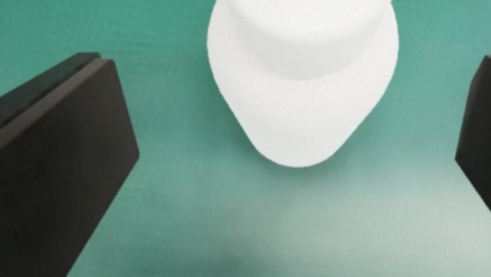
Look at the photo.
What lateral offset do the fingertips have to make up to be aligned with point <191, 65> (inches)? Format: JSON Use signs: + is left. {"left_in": 1.5}
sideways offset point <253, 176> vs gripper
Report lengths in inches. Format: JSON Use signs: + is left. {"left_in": 0.6}
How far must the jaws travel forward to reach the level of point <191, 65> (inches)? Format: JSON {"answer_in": 2.5}
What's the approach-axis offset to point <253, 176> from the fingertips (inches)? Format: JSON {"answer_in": 1.4}
